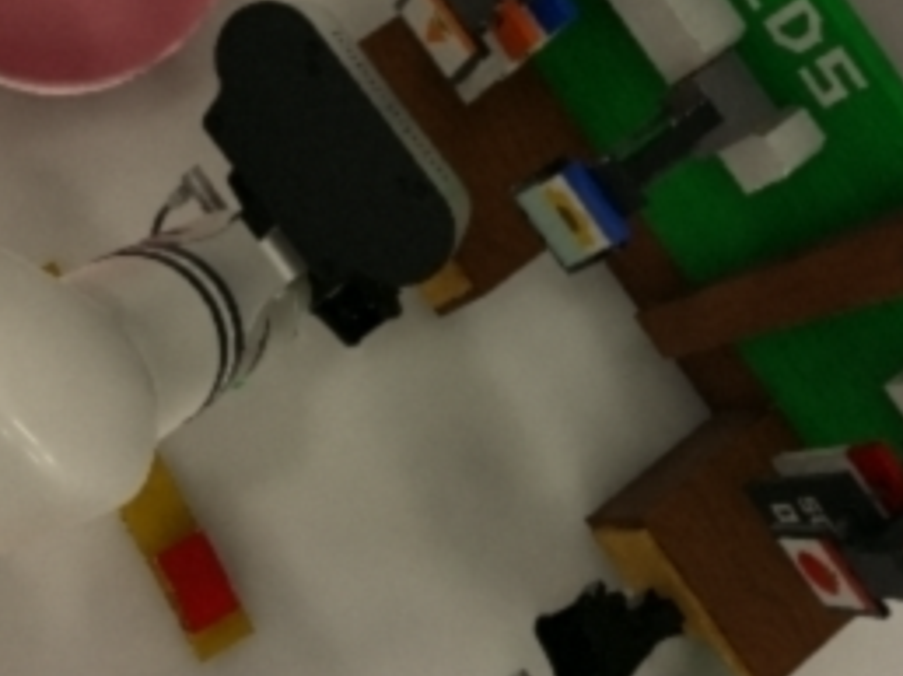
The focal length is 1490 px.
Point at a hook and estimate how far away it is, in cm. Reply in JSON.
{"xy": [733, 110], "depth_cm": 52.4}
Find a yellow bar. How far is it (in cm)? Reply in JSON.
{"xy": [194, 586], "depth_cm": 64.4}
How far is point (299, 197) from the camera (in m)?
0.45
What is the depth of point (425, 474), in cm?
69.9
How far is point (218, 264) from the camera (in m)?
0.47
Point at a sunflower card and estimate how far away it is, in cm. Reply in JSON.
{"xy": [596, 218], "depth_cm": 50.2}
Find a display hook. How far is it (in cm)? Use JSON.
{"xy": [820, 555], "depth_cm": 52.7}
